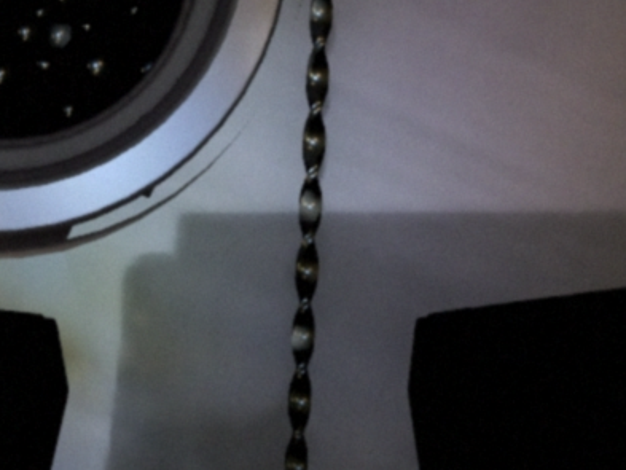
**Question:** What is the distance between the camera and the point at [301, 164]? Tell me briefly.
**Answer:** 17.4 cm.

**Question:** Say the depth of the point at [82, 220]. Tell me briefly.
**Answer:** Estimated at 17.2 cm.

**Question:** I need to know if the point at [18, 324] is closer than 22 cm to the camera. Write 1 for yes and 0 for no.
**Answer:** 1

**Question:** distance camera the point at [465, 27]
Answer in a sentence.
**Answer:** The point at [465, 27] sits about 17.7 cm away.

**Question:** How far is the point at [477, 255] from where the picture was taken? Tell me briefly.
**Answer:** Roughly 17.4 cm.

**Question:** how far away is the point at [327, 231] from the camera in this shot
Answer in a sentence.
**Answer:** It's roughly 17.3 cm from the lens.

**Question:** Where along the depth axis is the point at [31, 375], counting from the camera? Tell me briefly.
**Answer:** 9.4 cm, roughly.

